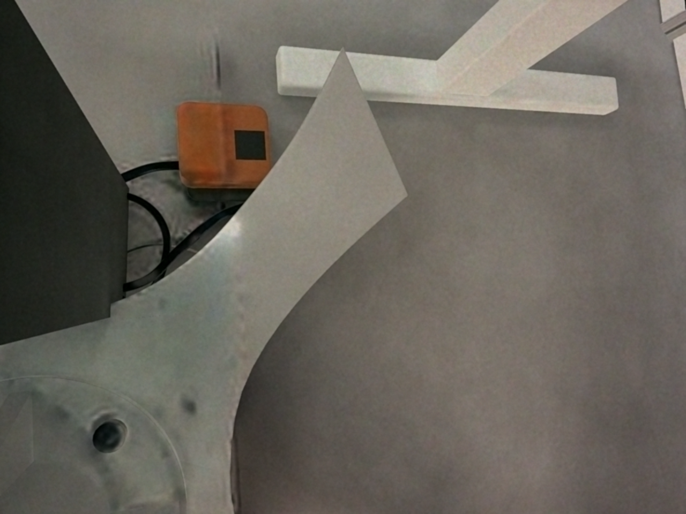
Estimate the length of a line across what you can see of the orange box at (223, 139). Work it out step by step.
Physical size ≈ 11.0 cm
Opposite edges: (223, 103), (223, 201)
Size in the image = 201 - 103 = 98 px
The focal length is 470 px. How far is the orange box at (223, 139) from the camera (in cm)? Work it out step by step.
Depth = focal length · physical size / size in the image = 470 · 11.0 / 98 = 52.8 cm
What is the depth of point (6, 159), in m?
0.185
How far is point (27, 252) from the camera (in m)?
0.209
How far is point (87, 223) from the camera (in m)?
0.326
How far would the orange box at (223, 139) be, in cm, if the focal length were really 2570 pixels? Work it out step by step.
Depth = focal length · physical size / size in the image = 2570 · 11.0 / 98 = 288.5 cm
